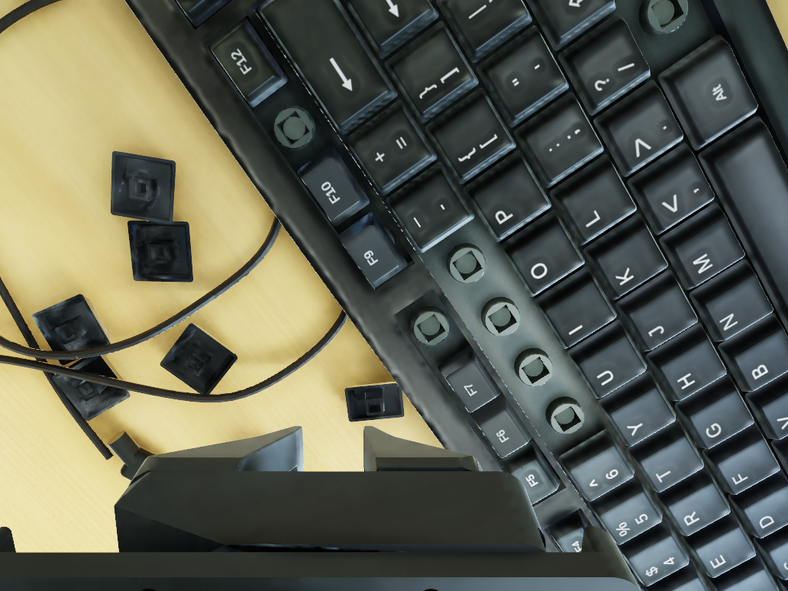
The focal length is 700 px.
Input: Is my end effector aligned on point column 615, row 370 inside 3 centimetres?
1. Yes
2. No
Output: 2.
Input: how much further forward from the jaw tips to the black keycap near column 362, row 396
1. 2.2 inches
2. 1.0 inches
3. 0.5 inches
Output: 2.
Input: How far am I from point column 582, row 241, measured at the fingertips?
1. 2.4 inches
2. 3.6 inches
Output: 2.
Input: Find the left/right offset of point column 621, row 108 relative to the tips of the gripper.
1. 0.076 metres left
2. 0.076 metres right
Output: 2.
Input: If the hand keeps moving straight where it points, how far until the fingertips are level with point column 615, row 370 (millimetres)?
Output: 5 millimetres
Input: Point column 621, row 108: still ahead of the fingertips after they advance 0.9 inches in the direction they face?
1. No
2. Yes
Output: 1.
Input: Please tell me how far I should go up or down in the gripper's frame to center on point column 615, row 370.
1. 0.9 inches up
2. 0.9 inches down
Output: 1.
